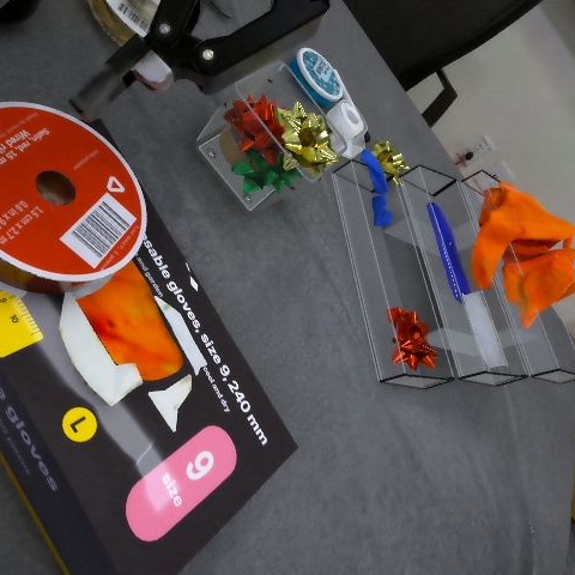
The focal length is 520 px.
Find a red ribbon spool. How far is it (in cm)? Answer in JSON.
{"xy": [29, 198], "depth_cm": 24.2}
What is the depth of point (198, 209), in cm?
43.1
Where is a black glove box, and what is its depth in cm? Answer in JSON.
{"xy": [115, 404], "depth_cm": 25.2}
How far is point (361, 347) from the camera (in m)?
0.498
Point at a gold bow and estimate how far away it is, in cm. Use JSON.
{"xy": [315, 151], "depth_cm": 41.9}
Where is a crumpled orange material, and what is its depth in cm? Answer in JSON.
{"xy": [533, 223], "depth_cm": 57.7}
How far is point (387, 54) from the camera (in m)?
1.504
